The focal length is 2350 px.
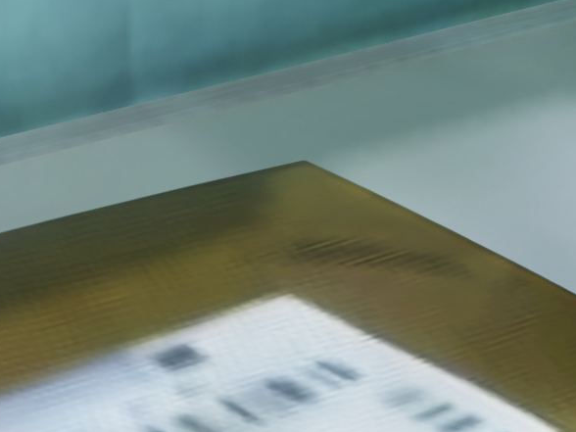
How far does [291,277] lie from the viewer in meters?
0.449

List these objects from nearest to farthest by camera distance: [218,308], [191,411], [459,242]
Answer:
1. [191,411]
2. [218,308]
3. [459,242]

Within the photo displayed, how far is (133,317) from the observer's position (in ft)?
1.410

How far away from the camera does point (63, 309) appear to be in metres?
0.431

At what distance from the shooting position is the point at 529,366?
420 millimetres

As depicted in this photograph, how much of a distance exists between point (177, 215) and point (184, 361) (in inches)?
2.50

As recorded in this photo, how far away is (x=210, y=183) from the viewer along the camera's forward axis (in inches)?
19.23

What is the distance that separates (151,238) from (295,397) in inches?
2.70

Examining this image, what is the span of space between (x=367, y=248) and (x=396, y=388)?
0.191 ft

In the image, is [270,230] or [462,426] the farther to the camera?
[270,230]

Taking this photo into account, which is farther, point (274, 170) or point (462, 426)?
point (274, 170)

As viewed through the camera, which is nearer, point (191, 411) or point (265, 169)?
point (191, 411)

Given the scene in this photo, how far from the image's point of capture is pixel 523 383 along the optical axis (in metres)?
0.414

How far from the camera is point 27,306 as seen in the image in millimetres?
431

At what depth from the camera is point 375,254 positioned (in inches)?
18.14

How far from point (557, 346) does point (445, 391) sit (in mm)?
29

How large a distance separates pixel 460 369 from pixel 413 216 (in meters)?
0.066

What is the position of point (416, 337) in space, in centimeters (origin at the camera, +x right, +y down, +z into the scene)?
(2.3, 2.2, 42.9)

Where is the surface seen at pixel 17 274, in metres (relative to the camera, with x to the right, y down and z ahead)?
(-0.051, 0.011, 0.443)

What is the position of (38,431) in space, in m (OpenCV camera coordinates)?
(-0.041, 0.036, 0.388)

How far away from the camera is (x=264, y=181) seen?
49.1cm

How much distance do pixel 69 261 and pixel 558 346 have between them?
9.5cm

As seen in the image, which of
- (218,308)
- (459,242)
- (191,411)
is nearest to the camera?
(191,411)
